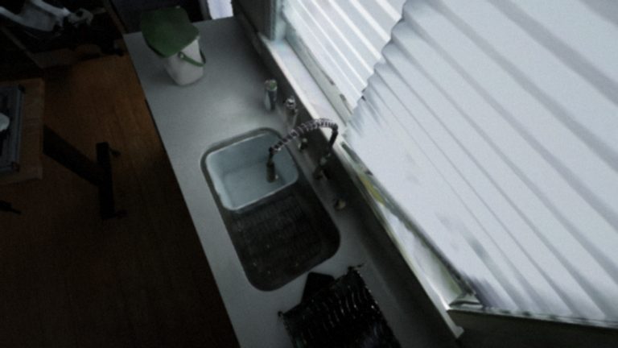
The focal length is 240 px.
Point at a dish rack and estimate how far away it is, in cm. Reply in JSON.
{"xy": [329, 309], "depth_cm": 83.9}
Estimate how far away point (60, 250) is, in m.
1.587
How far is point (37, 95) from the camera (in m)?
1.237
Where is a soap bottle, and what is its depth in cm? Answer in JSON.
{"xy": [291, 116], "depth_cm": 108.6}
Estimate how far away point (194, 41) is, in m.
1.027
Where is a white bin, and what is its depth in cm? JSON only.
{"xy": [177, 36], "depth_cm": 102.3}
